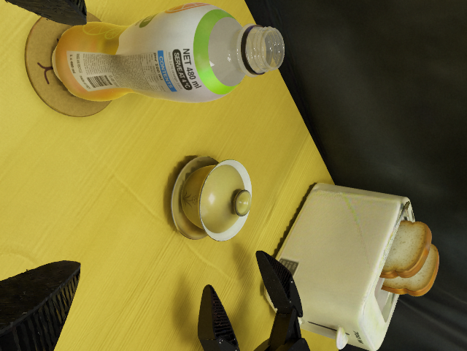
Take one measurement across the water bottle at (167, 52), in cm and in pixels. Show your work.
Actual span ≈ 6.0 cm
Endpoints: (160, 11), (177, 101)
Span in pixels = √((177 − 160)² + (101 − 11)²) = 92 px
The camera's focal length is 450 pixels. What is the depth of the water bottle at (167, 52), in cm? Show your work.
Depth = focal length × actual span / span in pixels = 450 × 6.0 / 92 = 29.3 cm
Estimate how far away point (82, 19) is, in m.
0.170
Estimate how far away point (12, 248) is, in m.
0.379
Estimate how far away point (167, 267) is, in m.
0.527
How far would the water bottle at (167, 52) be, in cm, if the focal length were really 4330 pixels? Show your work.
Depth = focal length × actual span / span in pixels = 4330 × 6.0 / 92 = 282.4 cm
